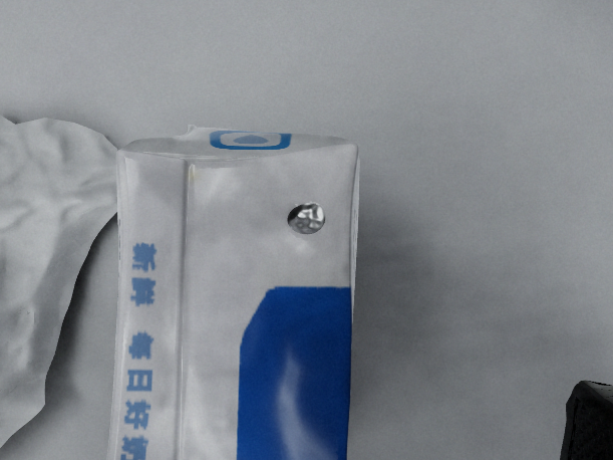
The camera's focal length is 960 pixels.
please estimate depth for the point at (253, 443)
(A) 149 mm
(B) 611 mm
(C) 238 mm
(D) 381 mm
A
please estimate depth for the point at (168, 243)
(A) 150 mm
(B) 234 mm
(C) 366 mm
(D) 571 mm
A
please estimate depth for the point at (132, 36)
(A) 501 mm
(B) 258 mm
B
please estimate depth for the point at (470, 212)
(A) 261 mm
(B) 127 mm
A
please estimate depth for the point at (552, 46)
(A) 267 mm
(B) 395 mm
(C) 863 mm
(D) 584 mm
A
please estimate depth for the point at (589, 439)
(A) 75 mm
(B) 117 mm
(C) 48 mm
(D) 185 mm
B
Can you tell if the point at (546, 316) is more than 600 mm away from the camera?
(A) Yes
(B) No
B
